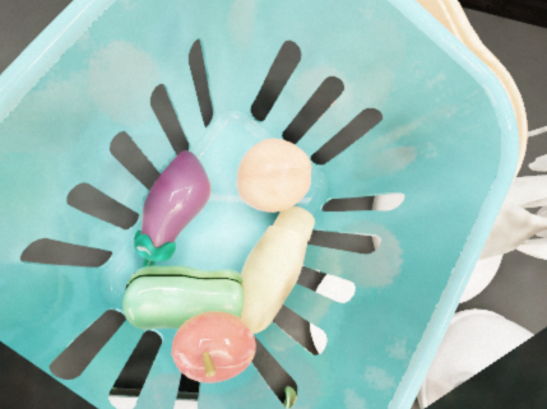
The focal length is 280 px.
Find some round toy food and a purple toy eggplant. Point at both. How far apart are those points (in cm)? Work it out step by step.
Round toy food: pixel (268, 170), depth: about 18.0 cm
Purple toy eggplant: pixel (167, 200), depth: about 17.5 cm
Gap in the image plane: about 6.7 cm
Depth gap = 18.0 - 17.5 = 0.5 cm
Straight-line distance = sqrt(gap in the image plane^2 + depth gap^2) = sqrt(6.7^2 + 0.5^2) = 6.7 cm
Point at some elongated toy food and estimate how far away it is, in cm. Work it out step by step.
Position in the image: (276, 252)
Edges: (248, 256), (297, 280)
Size in pixels = sqrt((297 - 248)^2 + (280 - 256)^2) = 55 px
True size: about 3.8 cm
Depth = focal length * true size / size in pixels = 280 * 3.8 / 55 = 19.3 cm
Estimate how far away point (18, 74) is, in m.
0.083
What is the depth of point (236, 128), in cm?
22.9
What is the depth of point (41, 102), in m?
0.091
